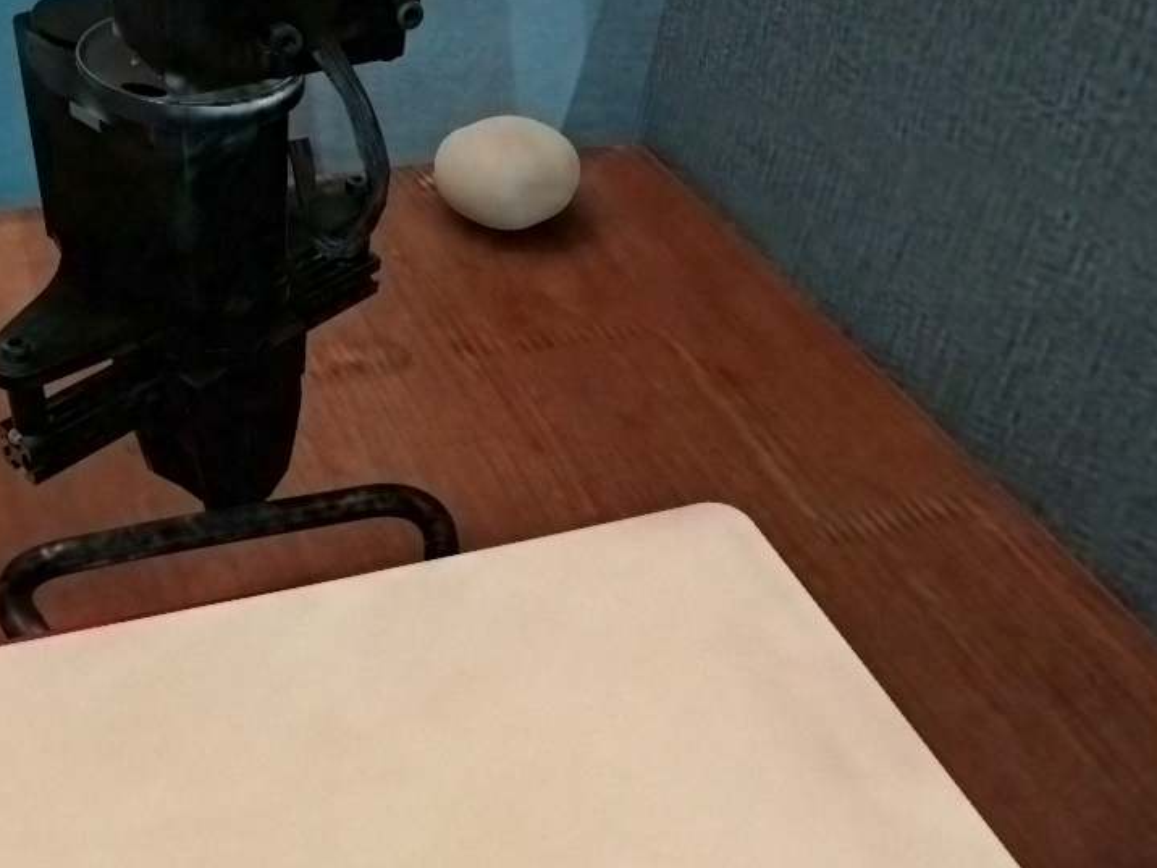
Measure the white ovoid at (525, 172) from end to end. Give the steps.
Physical size ≈ 5.5 cm
Endpoints: (434, 172), (579, 172)
Size in pixels = 579 − 434 = 145 px
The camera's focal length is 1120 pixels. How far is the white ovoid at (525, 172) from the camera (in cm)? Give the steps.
Depth = focal length × physical size ÷ size in pixels = 1120 × 5.5 ÷ 145 = 42.5 cm
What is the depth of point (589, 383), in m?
0.37
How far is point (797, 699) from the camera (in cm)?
16.0
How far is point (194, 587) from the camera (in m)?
0.29
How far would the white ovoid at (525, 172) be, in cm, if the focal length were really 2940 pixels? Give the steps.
Depth = focal length × physical size ÷ size in pixels = 2940 × 5.5 ÷ 145 = 111.5 cm
